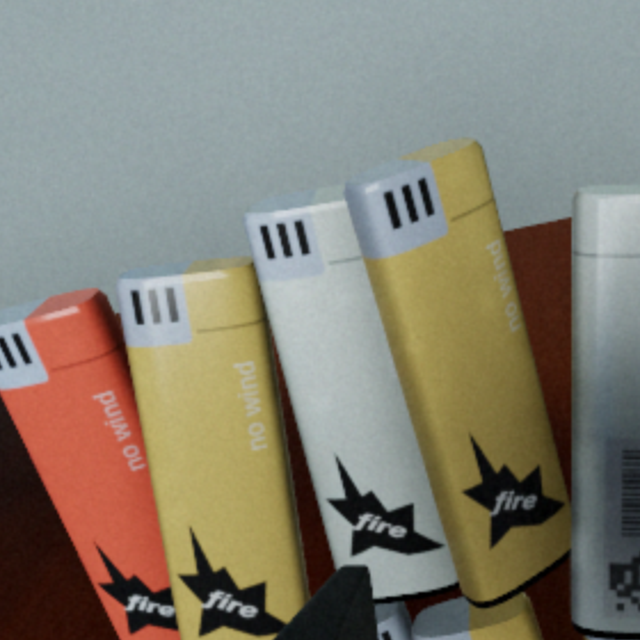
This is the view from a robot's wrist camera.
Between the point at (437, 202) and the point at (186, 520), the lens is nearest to the point at (437, 202).
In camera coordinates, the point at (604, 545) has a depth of 17.0 centimetres.
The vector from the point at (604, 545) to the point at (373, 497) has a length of 4.3 centimetres.
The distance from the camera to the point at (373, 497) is 18.4 centimetres.
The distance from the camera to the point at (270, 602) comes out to 19.0 centimetres.
